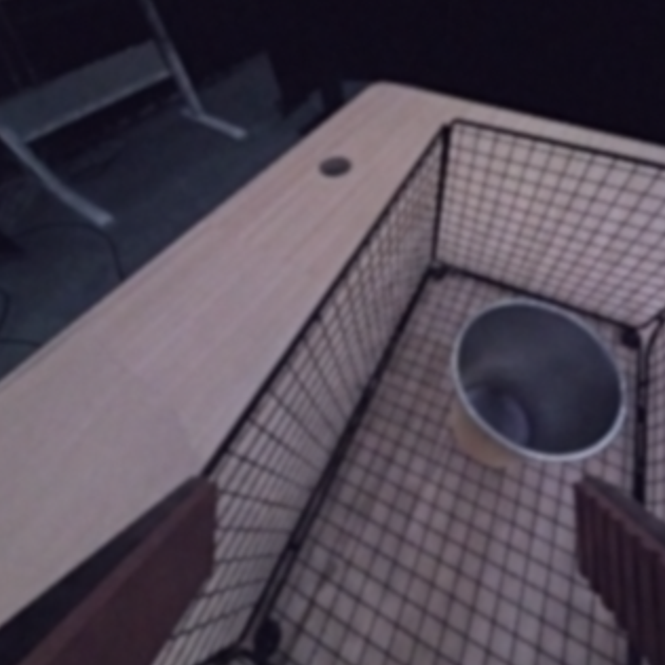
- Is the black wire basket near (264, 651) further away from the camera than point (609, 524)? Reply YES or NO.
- YES.
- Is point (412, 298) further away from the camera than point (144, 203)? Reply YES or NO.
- NO.
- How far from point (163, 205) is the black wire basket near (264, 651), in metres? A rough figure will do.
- Approximately 1.6 metres.
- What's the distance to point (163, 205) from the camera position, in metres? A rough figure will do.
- Approximately 1.5 metres.
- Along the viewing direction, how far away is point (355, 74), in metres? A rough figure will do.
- Approximately 1.5 metres.
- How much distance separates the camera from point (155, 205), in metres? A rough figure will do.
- Approximately 1.5 metres.
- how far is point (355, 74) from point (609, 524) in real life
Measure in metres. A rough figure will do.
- Approximately 2.0 metres.
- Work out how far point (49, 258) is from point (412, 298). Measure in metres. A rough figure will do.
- Approximately 1.6 metres.
